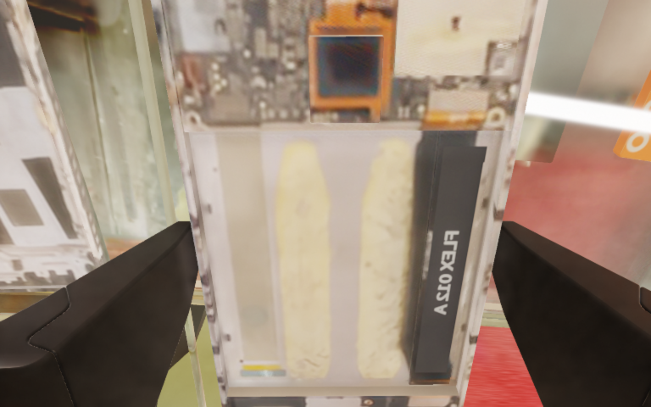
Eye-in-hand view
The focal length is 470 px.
Where along the depth axis is the spot at <240, 70>, counting from the camera (cm)? Just the number.

8.7

Where along the depth axis is the spot at <274, 147>, counting from the camera (cm)? Just the number.

9.7

Where along the depth axis is the spot at <191, 149>, counting from the camera (cm)? Just the number.

9.7

Where along the depth axis is the spot at <476, 246>, counting from the camera (cm)? Just the number.

10.9

Where along the depth axis is the spot at <511, 7>, counting from the camera (cm)? Just the number.

8.1

Where along the depth axis is the spot at <361, 324>, counting from the camera (cm)? Just the number.

12.1

How far is the spot at <511, 7> from the spot at <476, 246> (cm)? Just the number.

5.2

Could you estimate how far the spot at <464, 114> is from the camera (cm)? Just the number.

9.1

